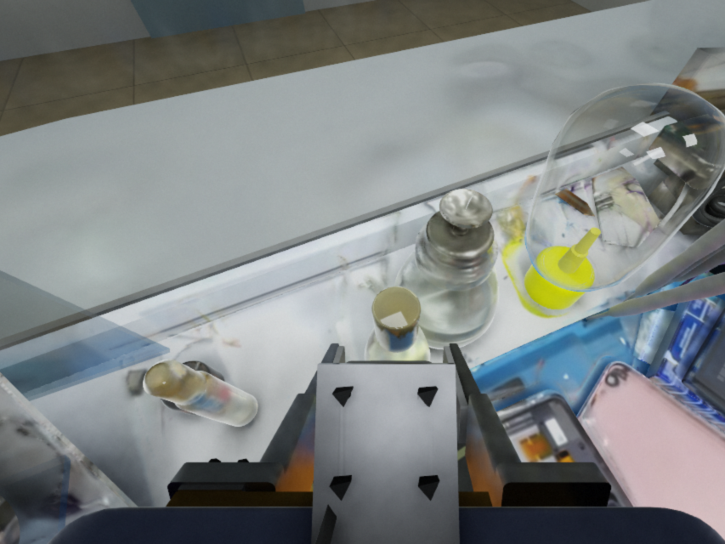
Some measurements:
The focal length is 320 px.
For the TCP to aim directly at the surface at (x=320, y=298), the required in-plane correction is 5.8 centimetres left and 0.5 centimetres up.
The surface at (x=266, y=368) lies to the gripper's left.
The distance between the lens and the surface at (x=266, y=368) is 21.8 centimetres.
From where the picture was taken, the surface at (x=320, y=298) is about 24.6 centimetres away.
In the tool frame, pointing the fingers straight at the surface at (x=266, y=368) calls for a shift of 8.7 centimetres left and 3.0 centimetres down.
